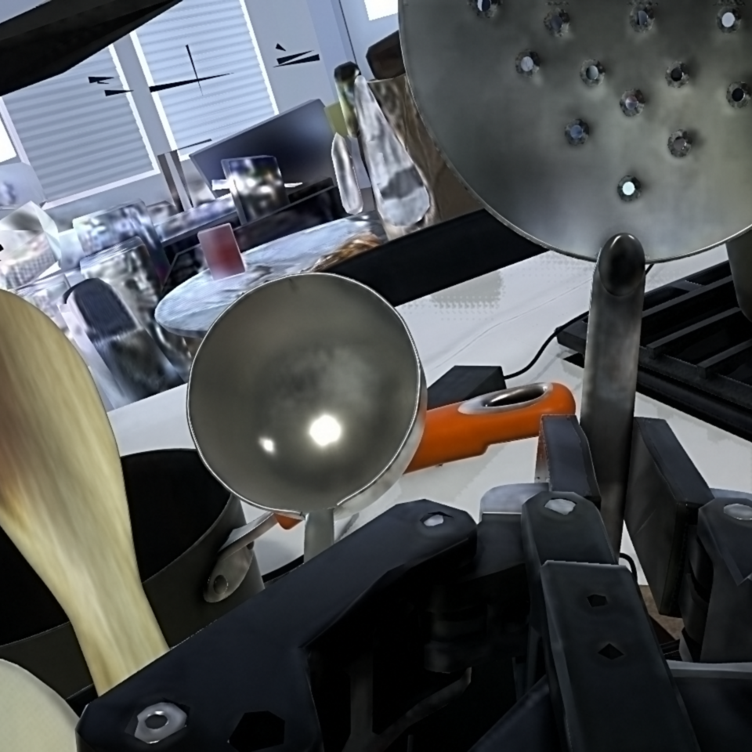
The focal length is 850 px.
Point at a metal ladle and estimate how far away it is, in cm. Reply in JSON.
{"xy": [276, 436], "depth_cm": 26.8}
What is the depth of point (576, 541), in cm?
11.5
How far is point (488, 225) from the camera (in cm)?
128.8
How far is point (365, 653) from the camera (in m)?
0.10
